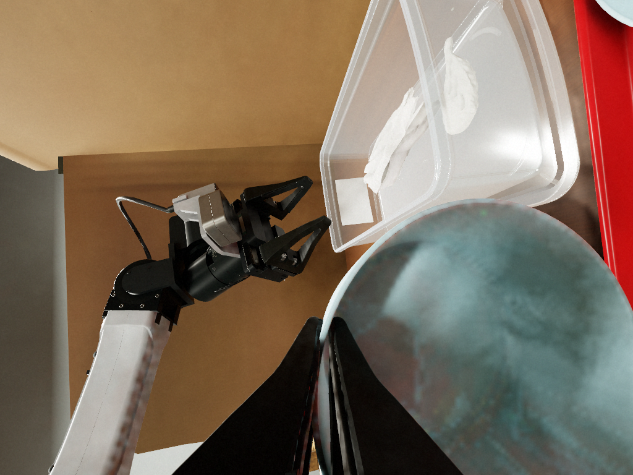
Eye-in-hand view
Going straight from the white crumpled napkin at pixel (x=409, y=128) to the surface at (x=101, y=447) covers 44.2 cm.
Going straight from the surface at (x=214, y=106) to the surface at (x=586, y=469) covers 67.7 cm.
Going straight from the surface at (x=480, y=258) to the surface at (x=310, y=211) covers 65.7 cm.
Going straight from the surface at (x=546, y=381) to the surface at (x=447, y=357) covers 4.0 cm.
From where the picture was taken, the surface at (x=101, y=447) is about 24.1 cm away.
